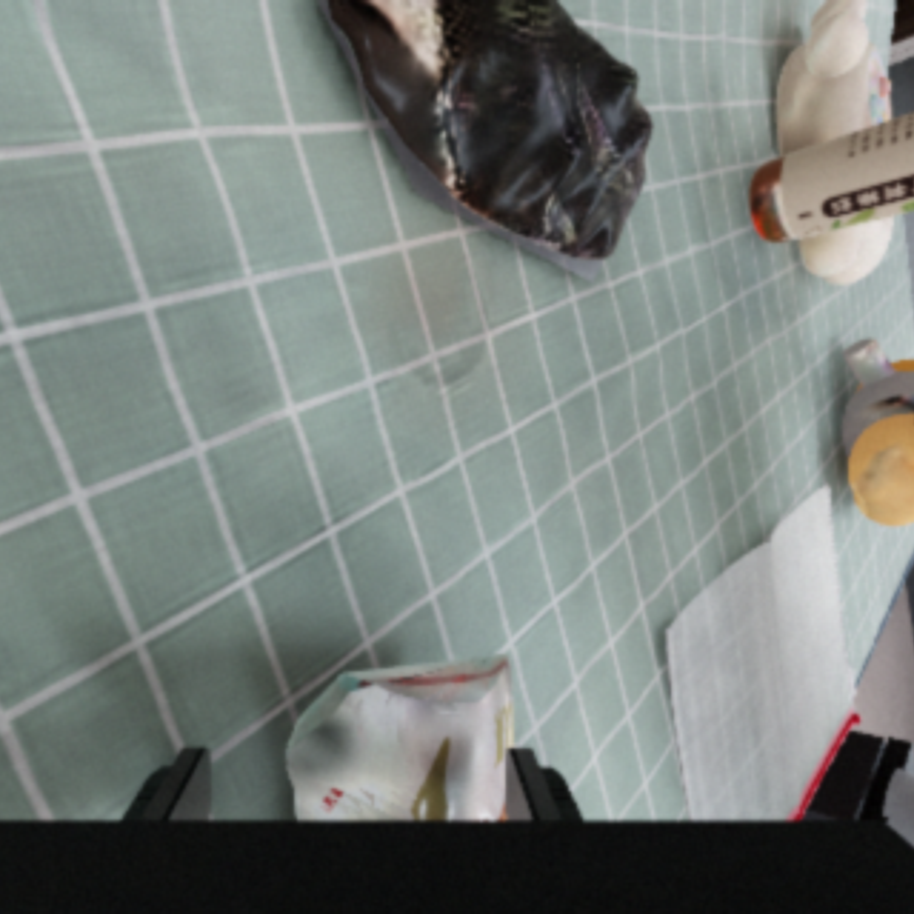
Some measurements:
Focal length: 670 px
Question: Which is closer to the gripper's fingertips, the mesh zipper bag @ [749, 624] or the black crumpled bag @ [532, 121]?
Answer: the black crumpled bag

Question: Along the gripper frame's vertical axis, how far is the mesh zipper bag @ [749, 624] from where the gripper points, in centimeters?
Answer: down: 6.0 centimetres

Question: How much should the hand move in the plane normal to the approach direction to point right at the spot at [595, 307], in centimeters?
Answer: right: 12.4 centimetres, then up: 15.9 centimetres

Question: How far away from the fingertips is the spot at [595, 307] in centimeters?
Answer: around 27.9 centimetres

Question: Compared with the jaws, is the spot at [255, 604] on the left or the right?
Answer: left

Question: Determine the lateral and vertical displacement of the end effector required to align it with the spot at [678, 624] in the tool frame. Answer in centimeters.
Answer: right: 19.2 centimetres, then down: 3.4 centimetres

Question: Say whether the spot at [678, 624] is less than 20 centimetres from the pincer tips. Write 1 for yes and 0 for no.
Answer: 0

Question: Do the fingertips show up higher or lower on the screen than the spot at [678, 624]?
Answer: lower

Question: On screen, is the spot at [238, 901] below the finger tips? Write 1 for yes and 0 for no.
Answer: 1

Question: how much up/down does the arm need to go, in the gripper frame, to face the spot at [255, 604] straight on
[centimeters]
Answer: up: 3.8 centimetres

